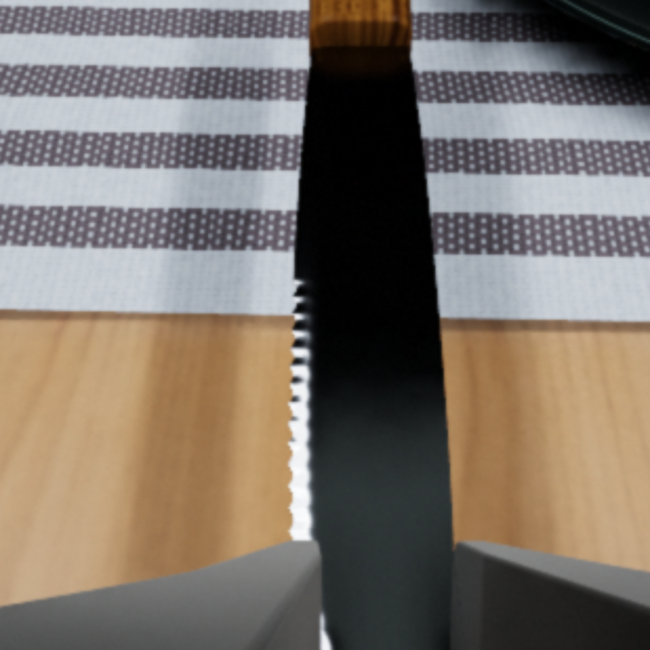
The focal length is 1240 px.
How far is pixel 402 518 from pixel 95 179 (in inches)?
5.62

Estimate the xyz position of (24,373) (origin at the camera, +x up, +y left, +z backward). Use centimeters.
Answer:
(-0.8, 5.1, -20.7)

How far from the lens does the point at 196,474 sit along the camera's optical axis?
194 mm

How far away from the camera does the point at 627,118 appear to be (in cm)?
25.2

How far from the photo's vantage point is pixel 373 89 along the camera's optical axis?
0.154 m

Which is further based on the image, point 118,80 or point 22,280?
point 118,80

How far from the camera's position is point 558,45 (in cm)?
27.0

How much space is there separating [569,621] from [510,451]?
0.445ft

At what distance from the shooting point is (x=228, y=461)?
0.641 feet

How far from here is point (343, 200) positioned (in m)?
0.140

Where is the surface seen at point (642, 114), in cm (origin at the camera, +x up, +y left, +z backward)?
(4.3, -6.5, -25.3)

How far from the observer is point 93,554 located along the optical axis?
0.602 ft

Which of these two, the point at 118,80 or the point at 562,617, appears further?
the point at 118,80

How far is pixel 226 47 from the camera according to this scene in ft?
0.881

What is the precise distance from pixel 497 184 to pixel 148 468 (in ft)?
0.295

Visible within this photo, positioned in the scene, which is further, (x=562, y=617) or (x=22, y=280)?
(x=22, y=280)
